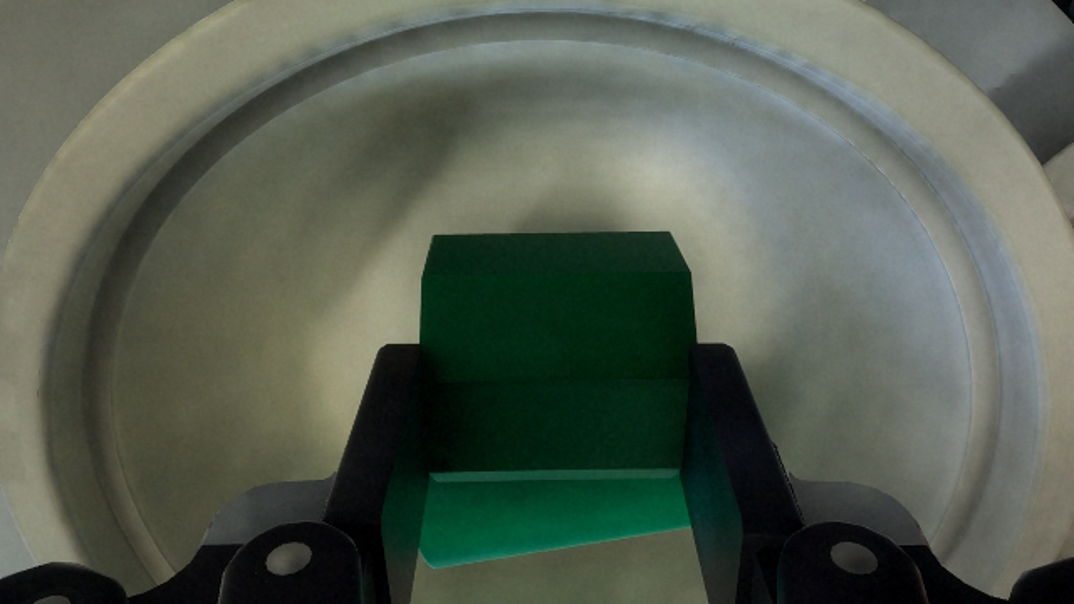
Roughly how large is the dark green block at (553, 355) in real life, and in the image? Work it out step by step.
True size ≈ 3.7 cm
Opposite edges: (421, 358), (687, 353)
Apparent size = √((687 − 421)² + (358 − 353)²) = 266 px
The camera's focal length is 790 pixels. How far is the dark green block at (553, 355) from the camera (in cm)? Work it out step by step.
Distance = focal length × true size / apparent size = 790 × 3.7 / 266 = 11.0 cm
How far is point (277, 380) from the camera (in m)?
0.158
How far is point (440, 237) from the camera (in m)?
0.125
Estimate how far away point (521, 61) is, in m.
0.117
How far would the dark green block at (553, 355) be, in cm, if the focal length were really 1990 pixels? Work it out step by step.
Distance = focal length × true size / apparent size = 1990 × 3.7 / 266 = 27.7 cm
